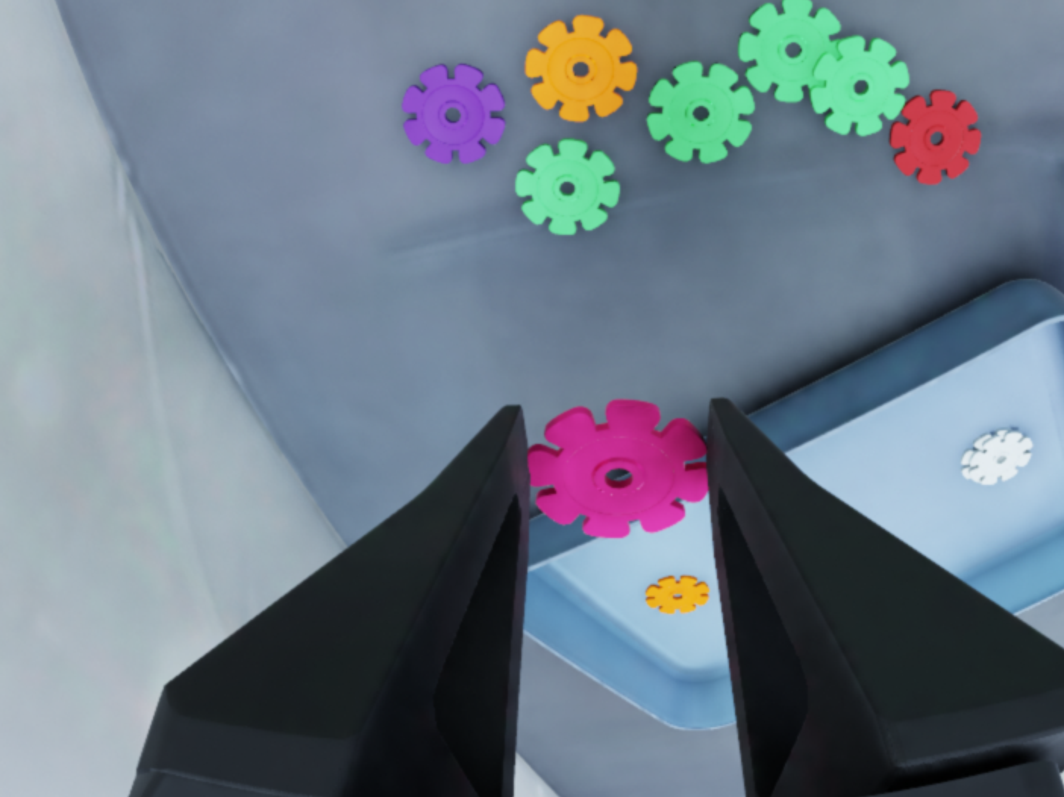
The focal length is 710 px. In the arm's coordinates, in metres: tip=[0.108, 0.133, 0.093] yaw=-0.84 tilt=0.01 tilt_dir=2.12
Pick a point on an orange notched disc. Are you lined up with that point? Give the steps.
Orange notched disc: pixel (564, 44)
Going straight down, the gripper lands at: (616, 166)
Gap right in the picture ≈ -0.014 m
Gap up in the picture ≈ 0.040 m
Picture right, in the arm's axes = (cos(yaw), sin(yaw)) = (cos(-0.84), sin(-0.84)) = (0.667, -0.745)
Picture up, in the arm's axes = (-sin(yaw), cos(yaw)) = (0.745, 0.667)
Move = gap right * picture right + gap up * picture up = -0.014 * (0.667, -0.745) + 0.040 * (0.745, 0.667) = (0.020, 0.037) m
Goal = tip + move = (0.108, 0.133) + (0.020, 0.037) = (0.128, 0.170) m
Length of the move = sqrt(0.020^2 + 0.037^2) = 0.042 m
Lined up (within 0.02 m)? 0.042 >= 0.02, so no
